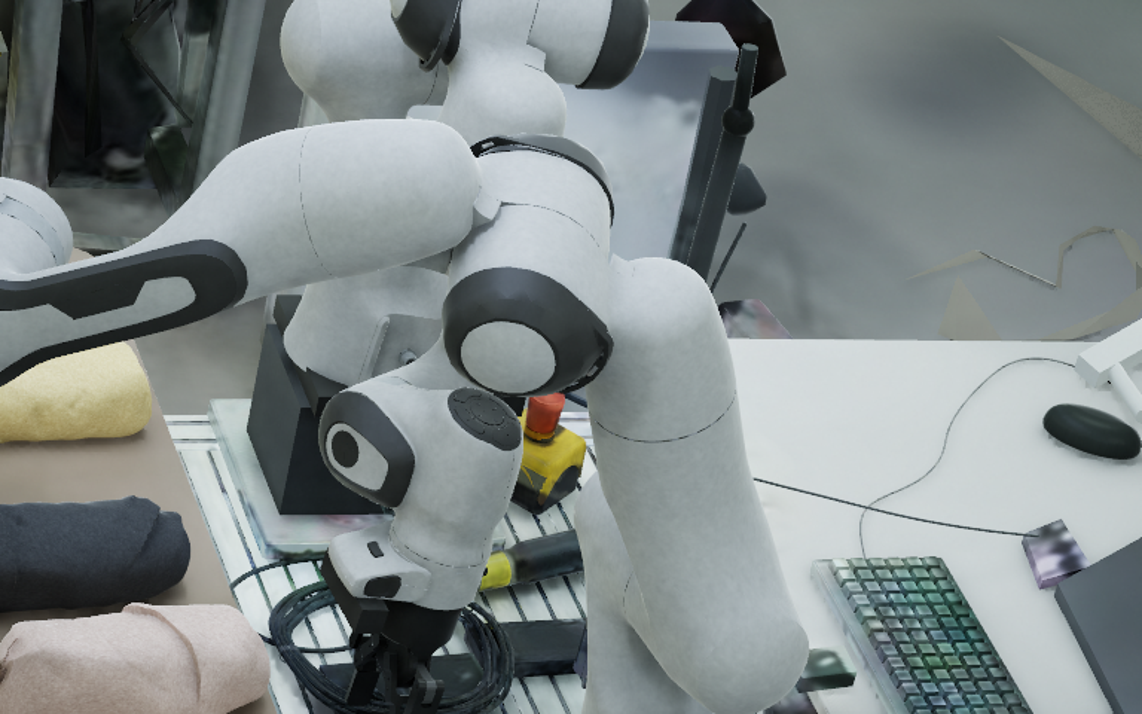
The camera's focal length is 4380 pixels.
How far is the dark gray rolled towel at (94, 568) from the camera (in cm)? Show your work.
True size ≈ 9.1 cm
Edges: (90, 501), (97, 606)
Size in pixels = √((97 − 90)² + (606 − 501)²) = 105 px
Distance from the camera = focal length × true size ÷ size in pixels = 4380 × 9.1 ÷ 105 = 379.6 cm
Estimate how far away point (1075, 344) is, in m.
4.59
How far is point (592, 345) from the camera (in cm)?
306.8
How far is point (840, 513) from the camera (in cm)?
423.1
